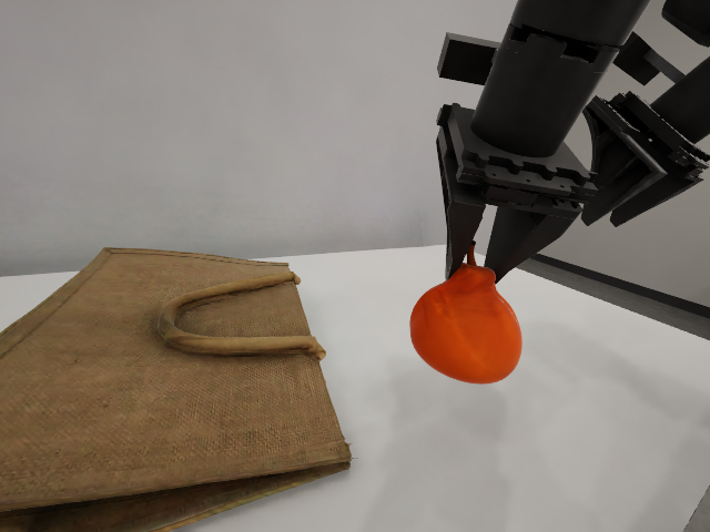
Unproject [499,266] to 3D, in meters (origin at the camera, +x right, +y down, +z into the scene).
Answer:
(0.106, 0.001, 0.217)

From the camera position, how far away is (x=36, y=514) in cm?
19.3

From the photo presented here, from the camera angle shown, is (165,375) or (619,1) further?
(165,375)

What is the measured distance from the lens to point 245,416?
0.771 feet

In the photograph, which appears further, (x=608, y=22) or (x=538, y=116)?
(x=538, y=116)

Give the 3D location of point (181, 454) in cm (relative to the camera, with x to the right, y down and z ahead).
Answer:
(-10.9, 12.0, 19.8)

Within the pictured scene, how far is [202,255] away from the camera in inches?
19.87

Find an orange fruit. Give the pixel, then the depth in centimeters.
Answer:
[462, 347], 19.8 centimeters

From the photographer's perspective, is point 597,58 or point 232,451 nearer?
point 597,58

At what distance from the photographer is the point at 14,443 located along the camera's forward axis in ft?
0.618

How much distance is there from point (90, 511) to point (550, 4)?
0.374 meters

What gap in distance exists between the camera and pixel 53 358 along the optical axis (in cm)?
26.3

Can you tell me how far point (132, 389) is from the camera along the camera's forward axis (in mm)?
242

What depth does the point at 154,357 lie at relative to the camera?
0.282m

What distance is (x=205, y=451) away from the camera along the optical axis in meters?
0.204

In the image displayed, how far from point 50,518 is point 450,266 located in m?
0.297

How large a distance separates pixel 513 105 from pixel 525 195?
4.9 centimetres

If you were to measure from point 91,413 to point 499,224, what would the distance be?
319mm
